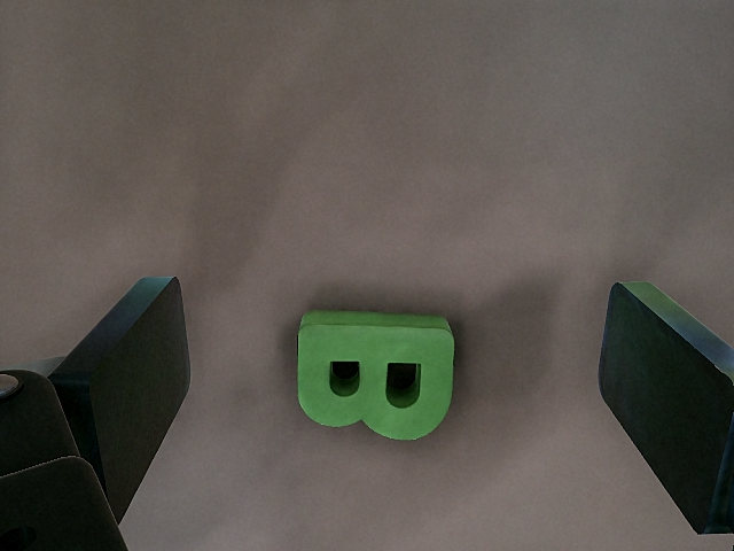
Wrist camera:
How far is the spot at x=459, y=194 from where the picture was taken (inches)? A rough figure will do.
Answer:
Somewhere near 5 inches.
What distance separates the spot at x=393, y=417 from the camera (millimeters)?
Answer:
It's 123 millimeters away.
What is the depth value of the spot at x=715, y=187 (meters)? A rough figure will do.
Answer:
Depth: 0.12 meters.
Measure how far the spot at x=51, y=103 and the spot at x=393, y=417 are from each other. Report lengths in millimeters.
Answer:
I'd say 89 millimeters.
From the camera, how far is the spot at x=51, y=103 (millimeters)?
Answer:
Roughly 113 millimeters from the viewpoint.
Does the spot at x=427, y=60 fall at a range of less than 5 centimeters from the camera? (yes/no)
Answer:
No.
